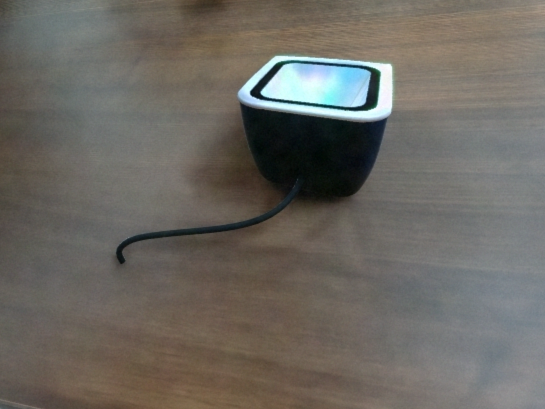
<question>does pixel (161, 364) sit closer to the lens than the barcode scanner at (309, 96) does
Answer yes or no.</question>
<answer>yes</answer>
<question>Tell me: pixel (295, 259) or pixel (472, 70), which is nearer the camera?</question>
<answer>pixel (295, 259)</answer>
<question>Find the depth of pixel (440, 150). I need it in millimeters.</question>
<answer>approx. 266mm</answer>
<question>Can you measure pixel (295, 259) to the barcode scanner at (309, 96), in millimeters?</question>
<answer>approx. 119mm</answer>
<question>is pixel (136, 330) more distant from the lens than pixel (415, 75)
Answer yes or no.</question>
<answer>no</answer>
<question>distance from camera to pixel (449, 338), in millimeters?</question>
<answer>approx. 206mm</answer>
